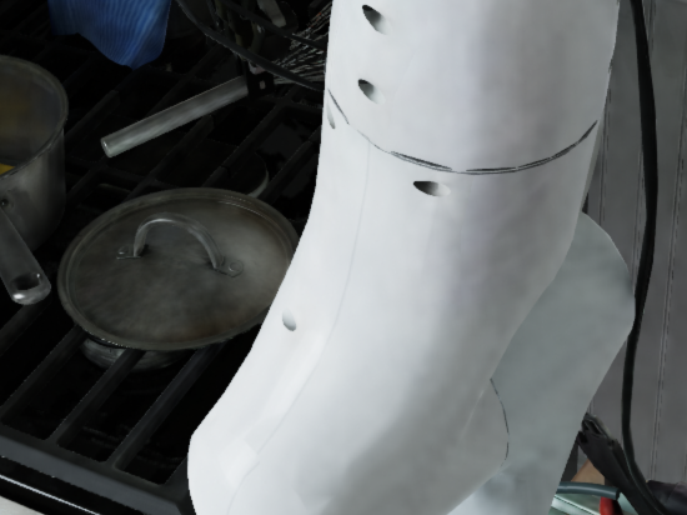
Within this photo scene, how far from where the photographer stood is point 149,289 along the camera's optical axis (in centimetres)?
124.8

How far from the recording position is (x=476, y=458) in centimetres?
73.2

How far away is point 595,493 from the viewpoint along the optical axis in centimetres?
114.4

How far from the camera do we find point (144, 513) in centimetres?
112.3

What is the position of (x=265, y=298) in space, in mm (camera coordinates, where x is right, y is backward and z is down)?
(-60, -1248, 31)

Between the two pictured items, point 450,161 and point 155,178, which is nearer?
point 450,161

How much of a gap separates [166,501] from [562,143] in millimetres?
574

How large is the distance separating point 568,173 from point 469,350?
0.09m

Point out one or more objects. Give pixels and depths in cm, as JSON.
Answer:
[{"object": "steel wire whisk", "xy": [145, 126], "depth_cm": 118.8}, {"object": "black stove grate", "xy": [40, 454], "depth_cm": 114.4}, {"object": "metal pot lid", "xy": [159, 261], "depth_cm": 126.7}]

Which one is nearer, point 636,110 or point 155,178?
point 155,178

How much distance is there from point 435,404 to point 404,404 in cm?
1.3

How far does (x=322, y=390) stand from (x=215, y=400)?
0.59m

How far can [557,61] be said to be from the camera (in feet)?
1.89

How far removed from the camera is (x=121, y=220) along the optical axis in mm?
1335

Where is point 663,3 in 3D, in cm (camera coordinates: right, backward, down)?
(32.6, -167.0, -25.9)

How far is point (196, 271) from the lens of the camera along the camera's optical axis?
1.26 meters

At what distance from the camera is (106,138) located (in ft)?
3.88
